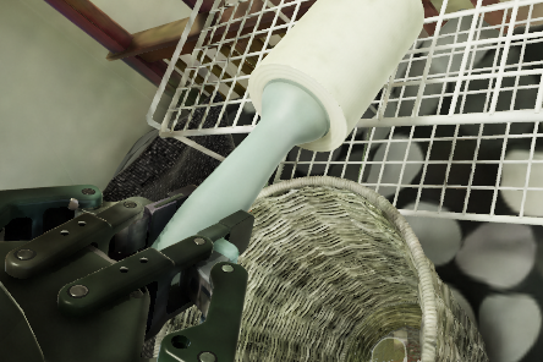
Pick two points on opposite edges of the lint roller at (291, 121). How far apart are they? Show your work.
Physical size ≈ 5.7 cm
Edges: (248, 91), (331, 150)
Apparent size = √((331 − 248)² + (150 − 91)²) = 102 px
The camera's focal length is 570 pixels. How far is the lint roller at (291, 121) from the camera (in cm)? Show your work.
Distance from the camera = focal length × physical size ÷ apparent size = 570 × 5.7 ÷ 102 = 31.9 cm
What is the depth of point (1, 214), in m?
0.218
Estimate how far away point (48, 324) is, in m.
0.173
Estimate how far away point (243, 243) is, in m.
0.267
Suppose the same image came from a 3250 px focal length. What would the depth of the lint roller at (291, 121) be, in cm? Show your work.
Distance from the camera = focal length × physical size ÷ apparent size = 3250 × 5.7 ÷ 102 = 181.6 cm
